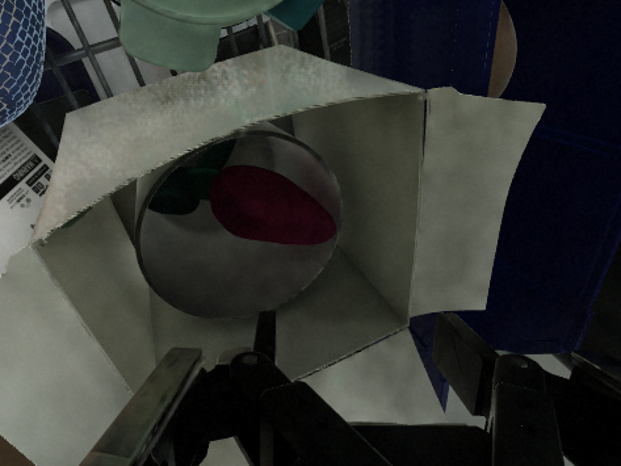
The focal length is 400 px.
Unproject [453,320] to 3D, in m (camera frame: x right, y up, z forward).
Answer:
(0.054, -0.034, 0.154)

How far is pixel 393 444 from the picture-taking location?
8.7 cm

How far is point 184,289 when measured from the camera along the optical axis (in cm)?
21.8

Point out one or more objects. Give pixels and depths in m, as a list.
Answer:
- pink plush radish (272,213): 0.203 m

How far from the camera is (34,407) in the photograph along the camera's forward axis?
0.397ft

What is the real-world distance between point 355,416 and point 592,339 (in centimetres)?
33.0

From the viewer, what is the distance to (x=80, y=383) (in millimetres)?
138

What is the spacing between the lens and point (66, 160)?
0.164 m

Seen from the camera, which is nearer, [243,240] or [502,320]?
[243,240]

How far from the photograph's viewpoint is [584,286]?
0.298 metres

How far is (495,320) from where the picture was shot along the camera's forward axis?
0.391 m

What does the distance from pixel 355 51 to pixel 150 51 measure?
0.475 feet

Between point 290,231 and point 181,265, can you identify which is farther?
point 181,265

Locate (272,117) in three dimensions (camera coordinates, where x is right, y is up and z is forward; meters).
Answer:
(-0.013, 0.037, 0.130)

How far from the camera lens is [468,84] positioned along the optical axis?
16.7 cm

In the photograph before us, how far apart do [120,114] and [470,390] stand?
19.3cm

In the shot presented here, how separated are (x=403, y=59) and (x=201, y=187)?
129 millimetres

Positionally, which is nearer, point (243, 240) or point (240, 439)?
point (240, 439)
